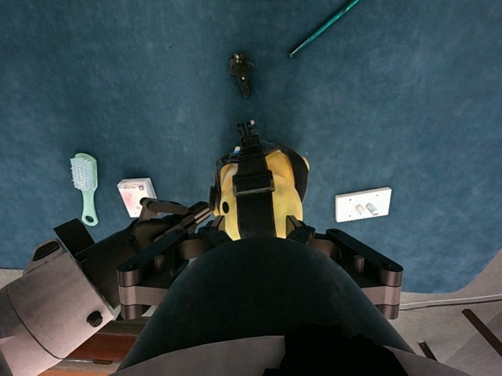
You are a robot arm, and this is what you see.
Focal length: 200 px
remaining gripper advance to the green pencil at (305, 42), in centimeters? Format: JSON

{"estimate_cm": 11.2}

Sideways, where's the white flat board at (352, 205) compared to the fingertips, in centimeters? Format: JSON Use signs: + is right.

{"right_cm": 19.4}

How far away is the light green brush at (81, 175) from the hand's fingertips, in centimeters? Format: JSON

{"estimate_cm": 35.4}

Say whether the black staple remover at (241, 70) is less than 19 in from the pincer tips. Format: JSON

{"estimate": true}

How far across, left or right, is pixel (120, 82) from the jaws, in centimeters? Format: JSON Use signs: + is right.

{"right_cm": -20.1}

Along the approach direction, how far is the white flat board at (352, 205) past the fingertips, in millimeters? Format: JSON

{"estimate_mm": 202}

